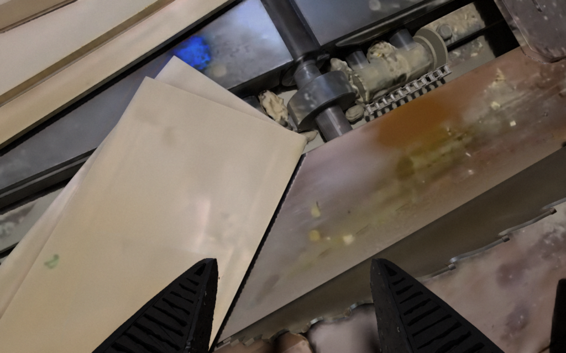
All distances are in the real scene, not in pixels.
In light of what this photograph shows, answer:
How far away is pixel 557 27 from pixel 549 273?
34.3cm

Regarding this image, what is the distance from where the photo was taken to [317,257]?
18.15 inches

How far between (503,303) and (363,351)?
184 millimetres

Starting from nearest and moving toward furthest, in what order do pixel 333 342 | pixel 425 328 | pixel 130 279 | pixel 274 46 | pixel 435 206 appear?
pixel 425 328 → pixel 130 279 → pixel 333 342 → pixel 435 206 → pixel 274 46

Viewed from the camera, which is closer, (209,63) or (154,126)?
(154,126)

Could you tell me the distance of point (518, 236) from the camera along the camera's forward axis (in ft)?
1.60

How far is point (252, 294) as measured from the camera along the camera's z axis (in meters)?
0.45

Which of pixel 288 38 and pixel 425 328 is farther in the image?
pixel 288 38

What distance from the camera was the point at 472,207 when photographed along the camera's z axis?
0.44 m

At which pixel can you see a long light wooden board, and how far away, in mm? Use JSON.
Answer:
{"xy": [76, 83], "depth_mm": 469}

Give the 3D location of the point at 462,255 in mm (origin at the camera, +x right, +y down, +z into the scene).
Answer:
(132, 58, 282)

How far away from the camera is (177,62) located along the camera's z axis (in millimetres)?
483

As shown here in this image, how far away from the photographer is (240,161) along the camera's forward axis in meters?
0.45

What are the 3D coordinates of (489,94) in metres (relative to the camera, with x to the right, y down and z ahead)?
(0.285, -0.114, 0.529)

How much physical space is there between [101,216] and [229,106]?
7.67 inches

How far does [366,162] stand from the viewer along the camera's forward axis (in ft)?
1.62

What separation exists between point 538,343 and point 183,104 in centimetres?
51.3

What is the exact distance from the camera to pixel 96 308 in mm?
404
